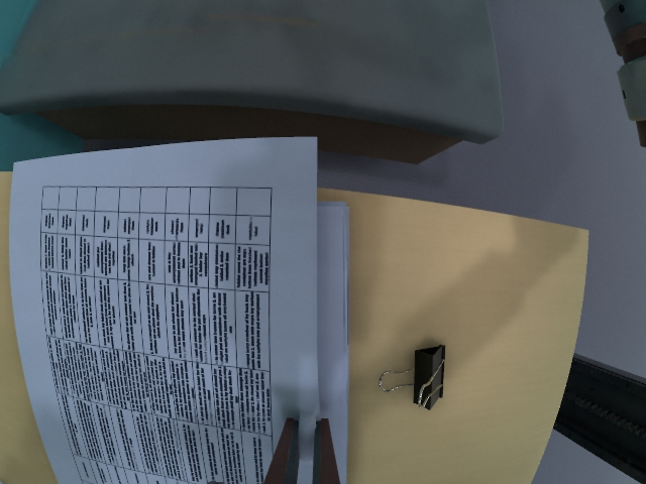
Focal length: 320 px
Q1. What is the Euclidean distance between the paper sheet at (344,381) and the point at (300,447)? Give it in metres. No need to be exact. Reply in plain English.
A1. It's about 0.05 metres.

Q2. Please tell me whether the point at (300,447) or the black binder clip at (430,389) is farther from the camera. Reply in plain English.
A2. The black binder clip at (430,389) lies farther out.

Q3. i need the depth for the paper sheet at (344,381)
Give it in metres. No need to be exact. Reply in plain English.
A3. Roughly 0.19 metres from the viewpoint.

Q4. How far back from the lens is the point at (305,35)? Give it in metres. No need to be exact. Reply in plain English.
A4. 0.48 metres, roughly.

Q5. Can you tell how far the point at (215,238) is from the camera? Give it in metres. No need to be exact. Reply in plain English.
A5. Looks like 0.17 metres.

